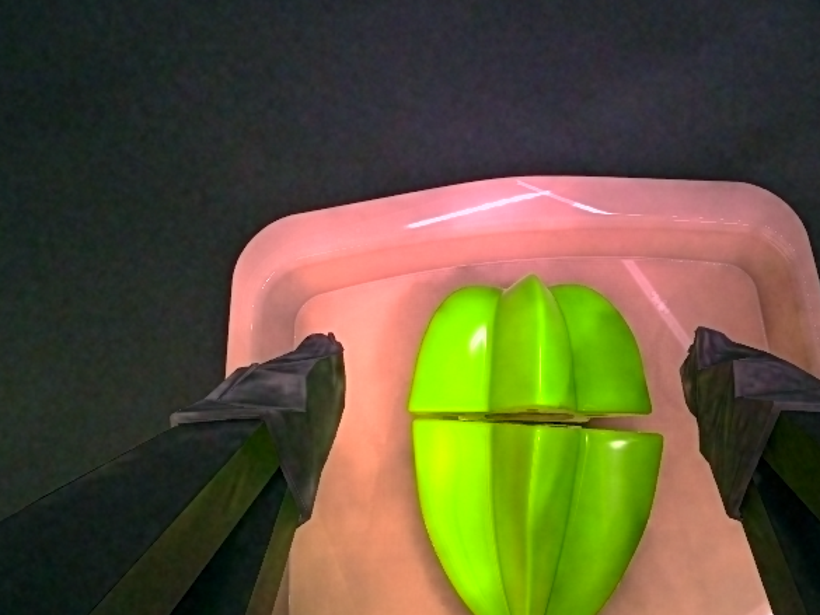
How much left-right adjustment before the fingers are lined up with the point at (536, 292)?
0.5 centimetres to the right
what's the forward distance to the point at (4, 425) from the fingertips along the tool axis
about 2.3 centimetres
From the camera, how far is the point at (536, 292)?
about 12.0 centimetres
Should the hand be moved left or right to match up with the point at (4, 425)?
left
